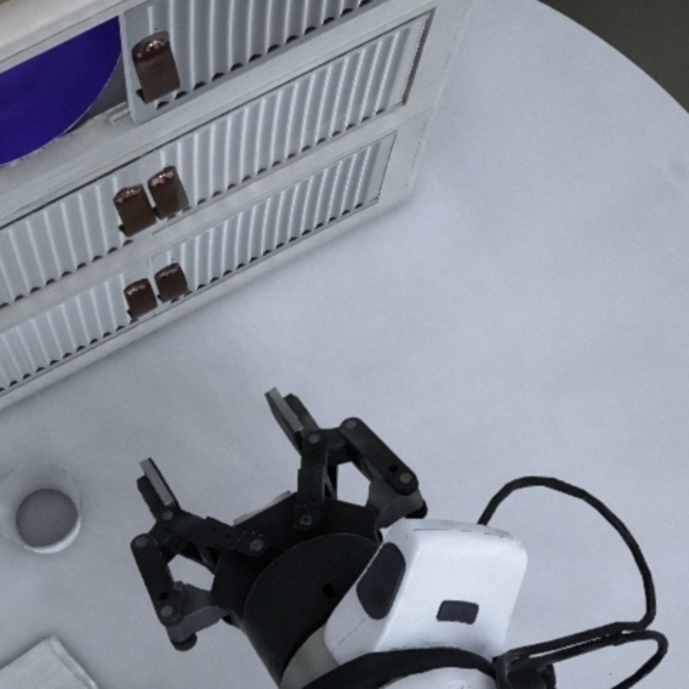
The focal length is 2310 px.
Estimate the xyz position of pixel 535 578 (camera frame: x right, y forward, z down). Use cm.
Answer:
(14.9, 180.9, 18.3)

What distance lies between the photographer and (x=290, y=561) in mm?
1021

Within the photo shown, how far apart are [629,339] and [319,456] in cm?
79.1

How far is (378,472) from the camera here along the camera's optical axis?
1.08m

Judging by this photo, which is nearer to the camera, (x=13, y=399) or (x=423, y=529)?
(x=423, y=529)

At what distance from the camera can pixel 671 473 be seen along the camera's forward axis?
1.83 metres

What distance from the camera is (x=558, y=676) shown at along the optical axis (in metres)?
1.80

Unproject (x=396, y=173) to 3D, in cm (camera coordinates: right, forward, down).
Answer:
(3.9, 174.8, -12.9)

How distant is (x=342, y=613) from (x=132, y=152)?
41.6 centimetres

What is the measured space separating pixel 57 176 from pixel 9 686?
60.7 cm

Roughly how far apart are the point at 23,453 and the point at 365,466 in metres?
0.75

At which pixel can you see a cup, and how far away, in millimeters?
(40, 512), 1791 millimeters

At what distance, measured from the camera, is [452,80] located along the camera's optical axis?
187.9 centimetres

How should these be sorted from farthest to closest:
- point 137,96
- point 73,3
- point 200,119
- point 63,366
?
point 63,366, point 200,119, point 137,96, point 73,3

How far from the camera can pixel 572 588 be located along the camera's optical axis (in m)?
1.81

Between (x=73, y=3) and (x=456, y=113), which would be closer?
(x=73, y=3)

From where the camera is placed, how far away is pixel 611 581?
1.81m

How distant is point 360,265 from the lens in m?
1.85
